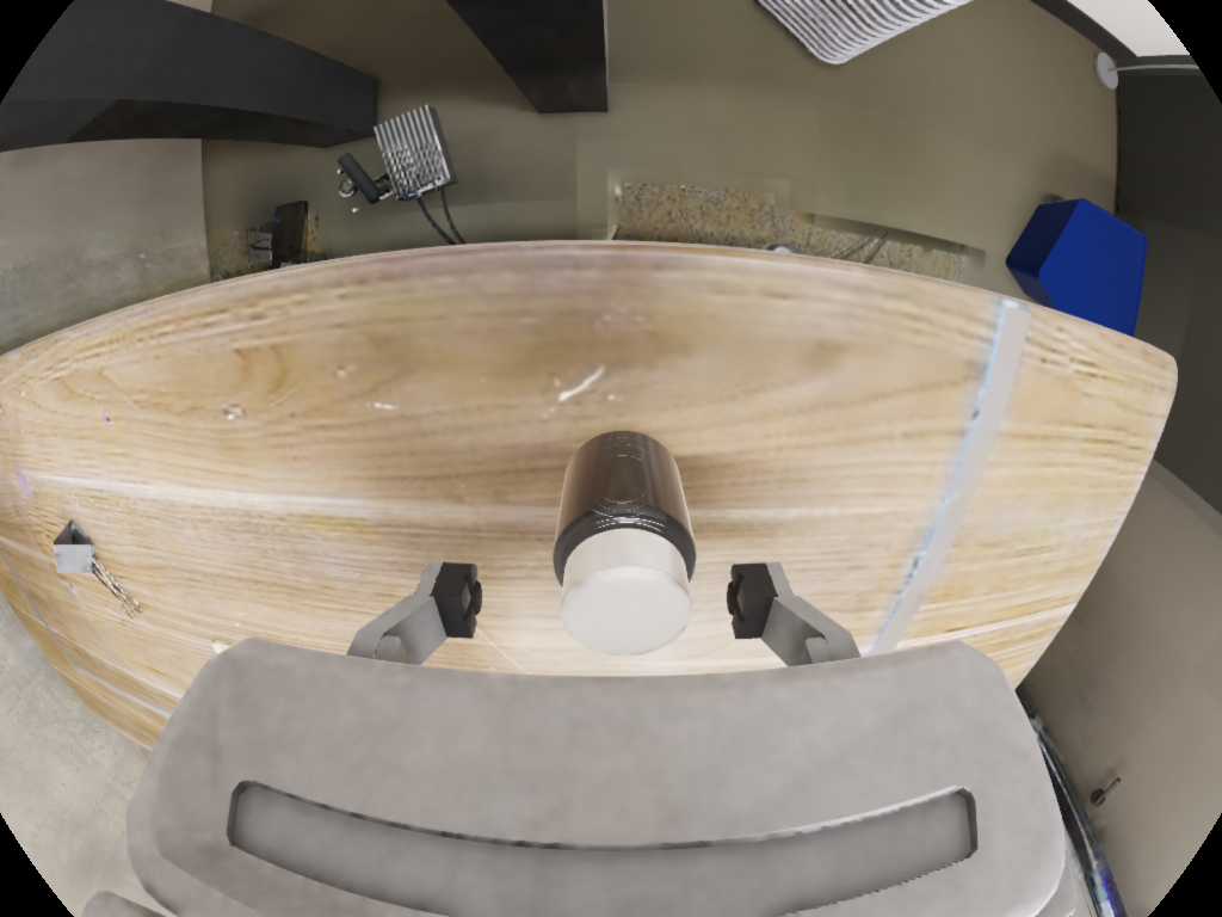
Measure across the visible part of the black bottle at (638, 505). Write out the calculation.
Real size ~ 4.2 cm
Edges: (559, 509), (686, 504)
Apparent size = sqrt((686 - 559)**2 + (509 - 504)**2) = 127 px
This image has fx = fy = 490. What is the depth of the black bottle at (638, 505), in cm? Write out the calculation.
Depth = focal length * real size / apparent size = 490 * 4.2 / 127 = 16.2 cm
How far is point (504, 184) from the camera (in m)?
0.881
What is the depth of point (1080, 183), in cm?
75.6
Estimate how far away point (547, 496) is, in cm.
20.7
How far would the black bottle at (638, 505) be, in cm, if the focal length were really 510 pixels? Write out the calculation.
Depth = focal length * real size / apparent size = 510 * 4.2 / 127 = 16.9 cm
